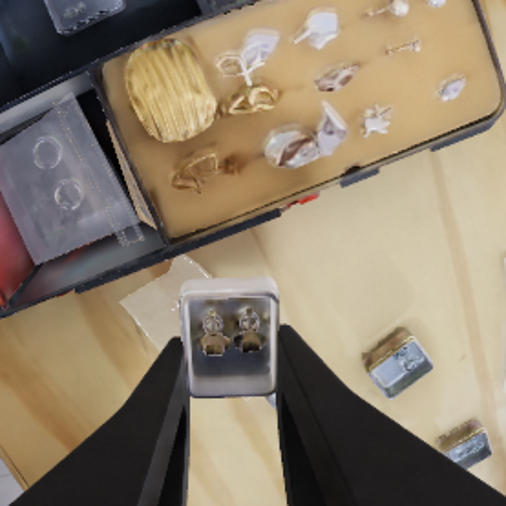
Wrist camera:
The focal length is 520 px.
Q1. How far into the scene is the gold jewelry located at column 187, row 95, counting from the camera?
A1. It's about 12.8 centimeters away.

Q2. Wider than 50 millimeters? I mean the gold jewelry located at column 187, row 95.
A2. No.

